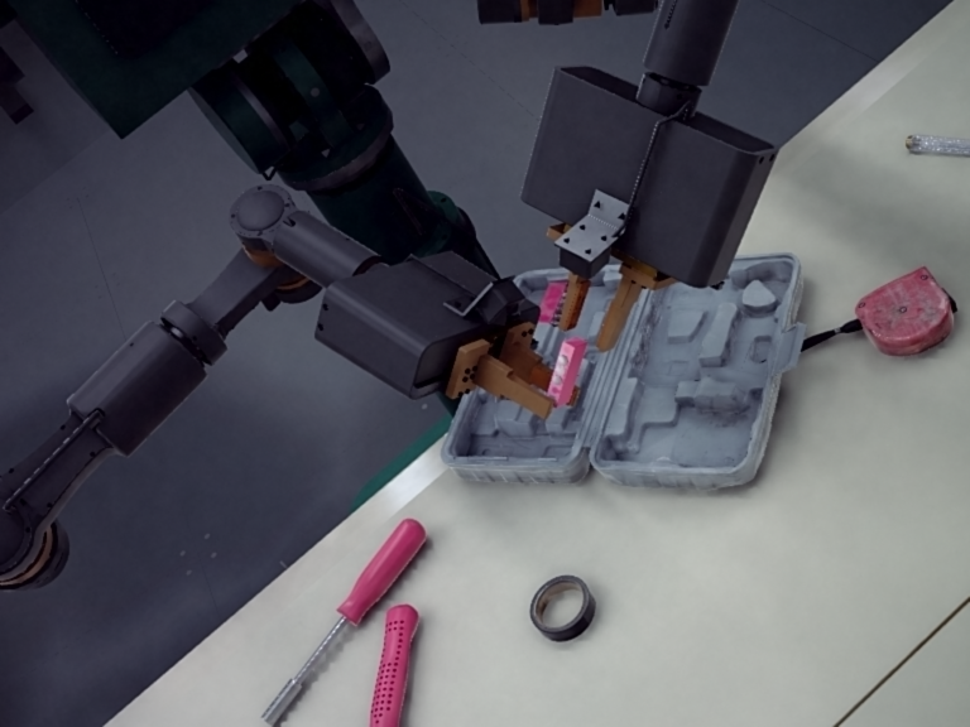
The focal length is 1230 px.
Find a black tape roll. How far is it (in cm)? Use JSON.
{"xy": [572, 627], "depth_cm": 79.1}
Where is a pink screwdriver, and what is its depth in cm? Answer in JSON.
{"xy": [380, 578], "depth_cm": 88.2}
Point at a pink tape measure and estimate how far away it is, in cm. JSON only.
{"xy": [911, 307], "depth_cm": 83.2}
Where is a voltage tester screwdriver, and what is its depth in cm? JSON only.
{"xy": [931, 141], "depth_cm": 93.8}
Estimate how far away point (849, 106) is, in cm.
102.1
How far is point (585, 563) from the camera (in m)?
0.834
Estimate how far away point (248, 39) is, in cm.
100.7
